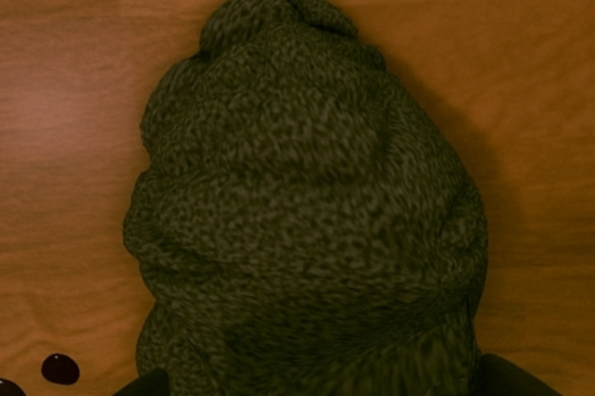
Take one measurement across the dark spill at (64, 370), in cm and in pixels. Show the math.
Actual size ≈ 1.7 cm
Edge pixels: (43, 363), (79, 375)
Size in the image = √((79 − 43)² + (375 − 363)²) = 38 px
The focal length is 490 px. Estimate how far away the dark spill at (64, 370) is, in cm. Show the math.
Distance from the camera = focal length × actual size ÷ size in the image = 490 × 1.7 ÷ 38 = 21.9 cm
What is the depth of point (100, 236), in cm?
20.5
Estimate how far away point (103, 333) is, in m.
0.216
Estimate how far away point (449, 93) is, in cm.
18.9
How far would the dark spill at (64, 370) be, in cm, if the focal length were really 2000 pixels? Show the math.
Distance from the camera = focal length × actual size ÷ size in the image = 2000 × 1.7 ÷ 38 = 89.5 cm
